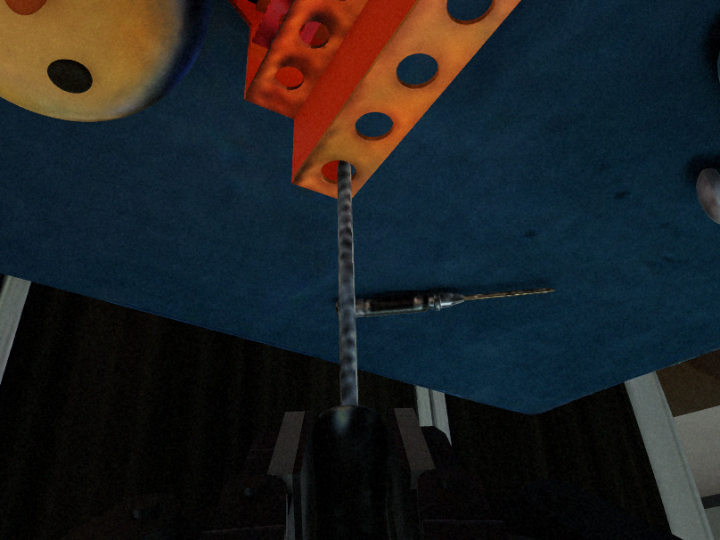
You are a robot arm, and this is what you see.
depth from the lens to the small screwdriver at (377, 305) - 451 millimetres
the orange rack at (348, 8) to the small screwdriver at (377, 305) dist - 286 millimetres
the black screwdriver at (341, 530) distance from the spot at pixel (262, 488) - 36 millimetres
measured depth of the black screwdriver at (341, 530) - 133 millimetres
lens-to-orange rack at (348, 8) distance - 189 millimetres
